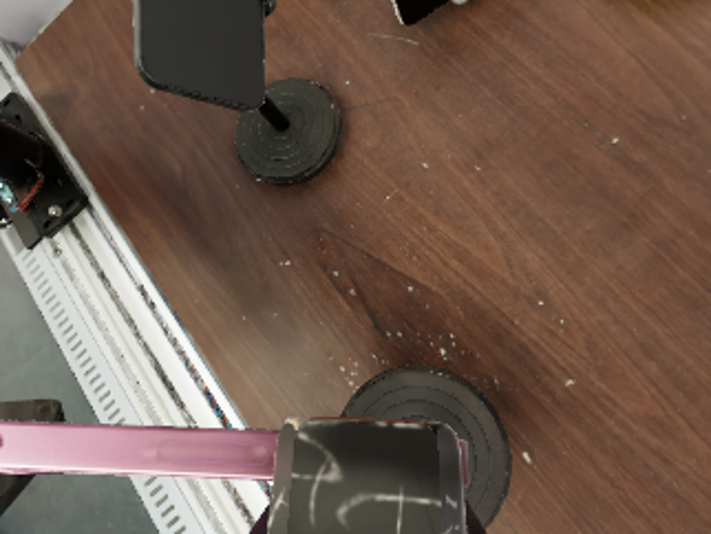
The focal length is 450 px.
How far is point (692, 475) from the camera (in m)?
0.332
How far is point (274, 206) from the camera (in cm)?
45.7
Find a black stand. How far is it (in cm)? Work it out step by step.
Location: (305, 137)
Edges: (251, 174), (328, 91)
Apparent size = √((328 - 251)² + (174 - 91)²) = 113 px
Actual size ≈ 11.3 cm
Distance from the camera = focal length · actual size / apparent size = 450 · 11.3 / 113 = 45.0 cm
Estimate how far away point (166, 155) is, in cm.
50.3
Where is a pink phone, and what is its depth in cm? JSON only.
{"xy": [182, 457], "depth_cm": 7.3}
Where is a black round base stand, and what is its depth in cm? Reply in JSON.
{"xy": [378, 517], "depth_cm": 6.0}
